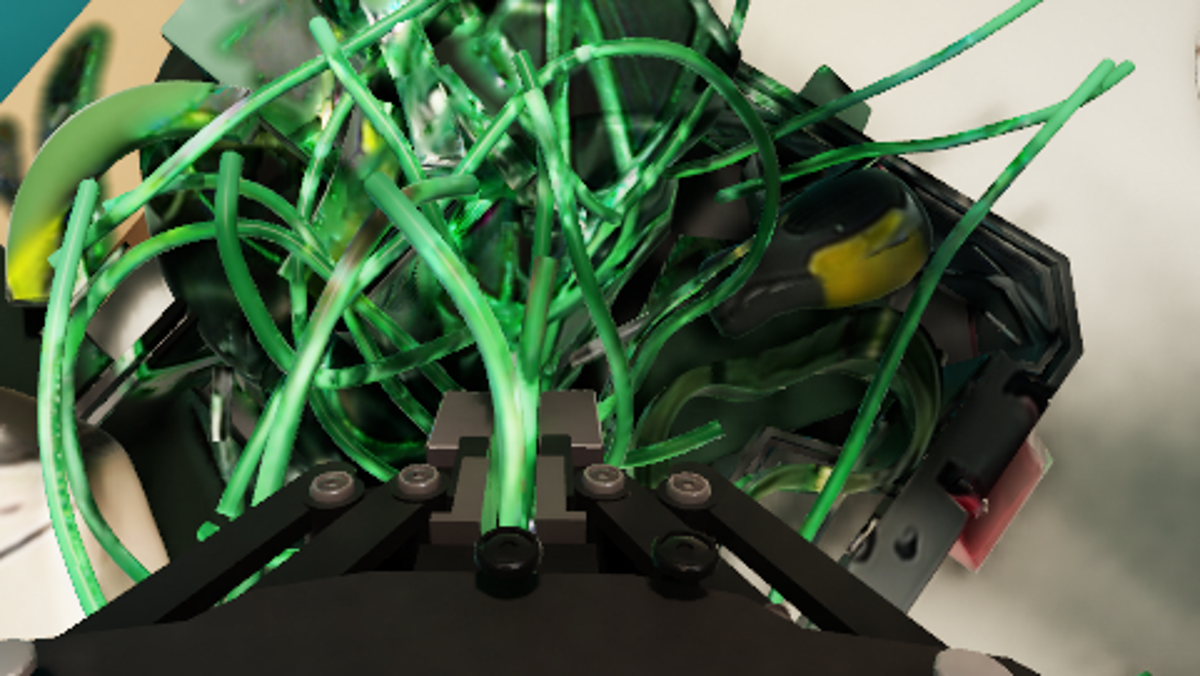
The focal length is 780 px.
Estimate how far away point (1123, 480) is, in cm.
24.6
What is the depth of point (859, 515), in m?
0.244
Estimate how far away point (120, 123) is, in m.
0.190
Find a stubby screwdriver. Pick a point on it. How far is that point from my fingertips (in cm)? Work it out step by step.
Where the fingertips would meet: at (520, 423), depth ≈ 12.6 cm
Stubby screwdriver: at (856, 228), depth ≈ 19.3 cm
Forward = object depth - fingertip depth = 19.3 - 12.6 = 6.7 cm
Right of the fingertips ≈ 8.0 cm
Down from the fingertips ≈ -4.1 cm
Straight-line distance = √(forward² + right² + down²) = √(6.7² + 8.0² + (-4.1)²) = 11.2 cm
